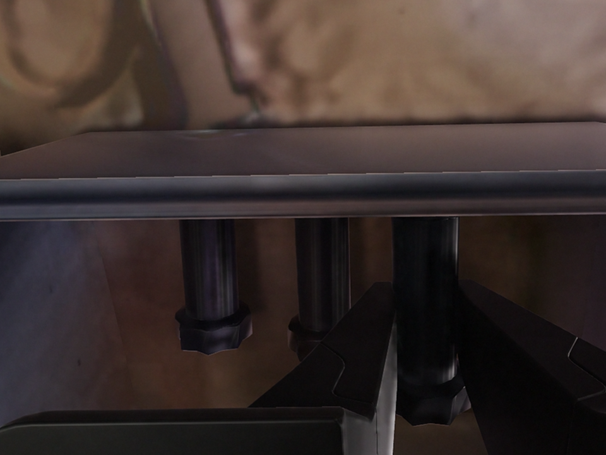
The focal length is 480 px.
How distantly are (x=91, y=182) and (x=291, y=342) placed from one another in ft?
0.232

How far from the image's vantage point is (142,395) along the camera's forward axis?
153 millimetres

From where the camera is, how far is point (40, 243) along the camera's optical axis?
0.380 ft

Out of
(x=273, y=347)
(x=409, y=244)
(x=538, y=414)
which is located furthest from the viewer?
(x=273, y=347)

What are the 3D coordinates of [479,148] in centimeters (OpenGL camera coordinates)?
(3.2, 1.4, -8.4)

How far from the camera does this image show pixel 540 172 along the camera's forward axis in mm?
64

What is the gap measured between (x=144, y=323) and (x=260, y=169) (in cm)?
8.6

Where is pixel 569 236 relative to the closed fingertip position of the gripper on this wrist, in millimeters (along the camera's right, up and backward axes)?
(44, 15, -13)

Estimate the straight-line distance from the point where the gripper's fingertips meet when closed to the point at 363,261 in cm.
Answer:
2.5

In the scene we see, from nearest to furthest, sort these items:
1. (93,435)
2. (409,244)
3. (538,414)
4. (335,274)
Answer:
(93,435), (538,414), (409,244), (335,274)

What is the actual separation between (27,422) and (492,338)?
6.5cm

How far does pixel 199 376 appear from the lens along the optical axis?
148 millimetres

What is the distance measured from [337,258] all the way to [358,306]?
27 mm

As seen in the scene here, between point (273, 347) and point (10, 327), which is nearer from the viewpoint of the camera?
point (10, 327)

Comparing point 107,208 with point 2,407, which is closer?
point 107,208

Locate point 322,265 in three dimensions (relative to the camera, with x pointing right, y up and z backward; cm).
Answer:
(0.5, -0.9, -11.4)

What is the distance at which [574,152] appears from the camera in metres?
0.078

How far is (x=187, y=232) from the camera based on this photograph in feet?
0.381

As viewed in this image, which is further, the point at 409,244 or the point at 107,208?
the point at 409,244

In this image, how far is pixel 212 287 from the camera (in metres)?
0.119

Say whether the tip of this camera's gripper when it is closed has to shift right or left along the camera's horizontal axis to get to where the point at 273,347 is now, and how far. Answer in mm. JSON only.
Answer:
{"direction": "left", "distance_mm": 34}

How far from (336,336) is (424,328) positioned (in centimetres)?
2.6

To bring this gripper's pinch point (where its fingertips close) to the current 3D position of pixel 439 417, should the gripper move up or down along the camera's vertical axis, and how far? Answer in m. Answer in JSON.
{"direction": "down", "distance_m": 0.022}

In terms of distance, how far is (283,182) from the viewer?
0.067m

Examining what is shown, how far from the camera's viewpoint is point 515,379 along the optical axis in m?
0.068

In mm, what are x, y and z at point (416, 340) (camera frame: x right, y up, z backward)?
(23, -23, -94)

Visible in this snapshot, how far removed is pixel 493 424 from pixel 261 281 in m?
0.073
